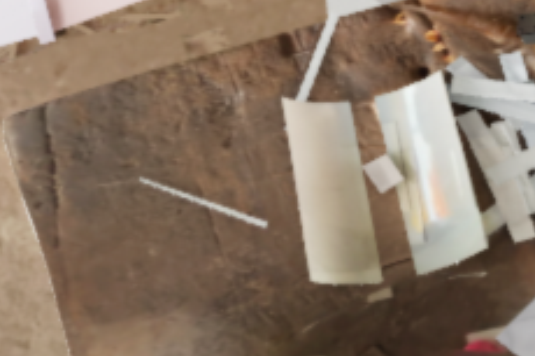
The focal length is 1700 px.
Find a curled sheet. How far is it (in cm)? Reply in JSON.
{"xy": [454, 233], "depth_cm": 169.4}
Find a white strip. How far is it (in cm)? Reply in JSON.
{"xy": [459, 84], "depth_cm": 181.8}
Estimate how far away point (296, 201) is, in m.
1.726
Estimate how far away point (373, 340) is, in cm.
162.7
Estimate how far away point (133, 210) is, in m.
1.711
